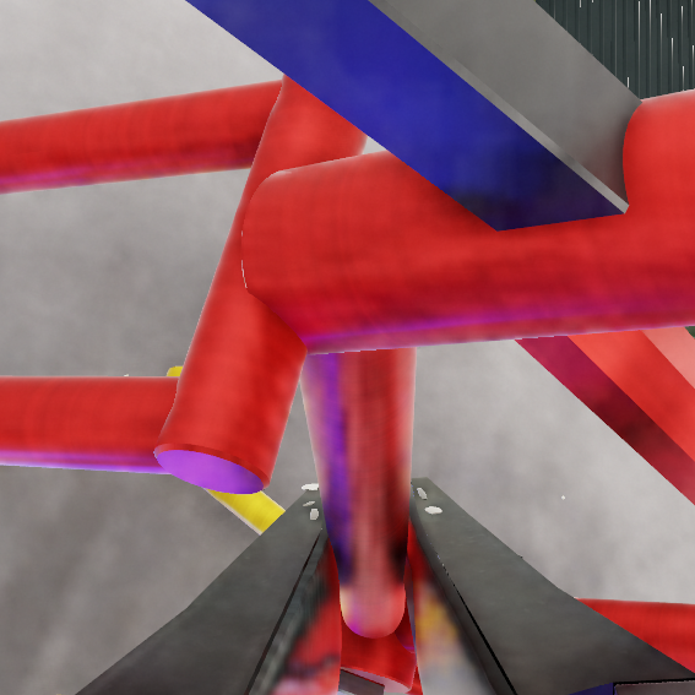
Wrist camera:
<question>Compare the depth of the spot at pixel (651, 542) and the spot at pixel (195, 601); which is closer to the camera?
A: the spot at pixel (195, 601)
B: the spot at pixel (651, 542)</question>
<answer>A: the spot at pixel (195, 601)</answer>
<question>Please tell me the depth of the spot at pixel (640, 452) as seen from the camera.
A: 3.5 cm
B: 7.1 cm</question>
<answer>B: 7.1 cm</answer>
<question>How far does the camera sit from the spot at pixel (144, 266)?
A: 19.0 cm
B: 5.1 cm
C: 2.7 cm
D: 9.9 cm</question>
<answer>A: 19.0 cm</answer>
<question>How far is the spot at pixel (308, 152) from the spot at pixel (144, 266)?
A: 12.8 cm
B: 23.4 cm
C: 7.0 cm</question>
<answer>A: 12.8 cm</answer>
<question>Distance of the spot at pixel (679, 18) relative to the spot at pixel (640, 452)?
A: 11.4 cm
B: 25.0 cm</question>
<answer>B: 25.0 cm</answer>
<question>How much further from the lens than the spot at pixel (397, 396) is the spot at pixel (679, 18)?
A: 21.2 cm
B: 10.2 cm</question>
<answer>A: 21.2 cm</answer>
<question>Determine whether the spot at pixel (308, 152) is located at a distance greater than 3.2 cm from the camera.
A: Yes
B: No</question>
<answer>A: Yes</answer>
